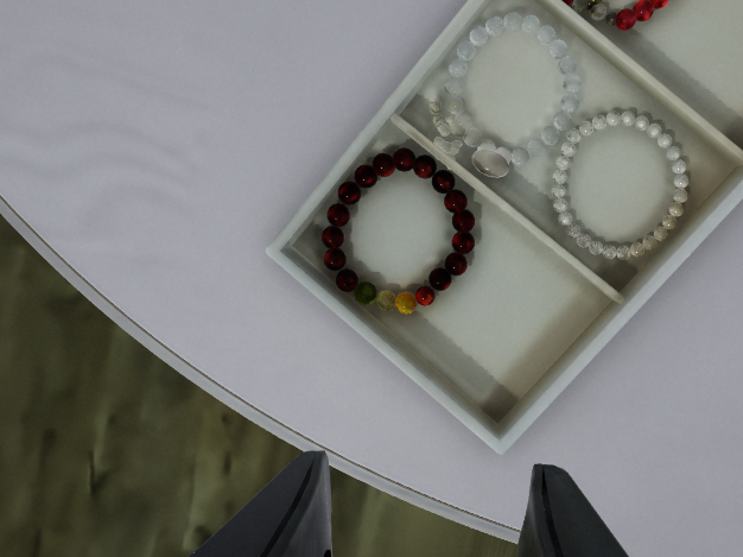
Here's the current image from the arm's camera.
Input: Tell me the distance from the viewpoint to the clear bead bracelet seen at (493, 160).
Output: 0.327 m
Input: To pick up the dark red bead bracelet seen at (442, 277), how wide is it across?
Output: 0.070 m
Input: Set the gripper width for the clear bead bracelet seen at (493, 160): how wide is it?
Output: 0.058 m
Input: Does the white bead bracelet seen at (585, 131) fit in 0.09 m of space side to side? Return a boolean.
Output: True
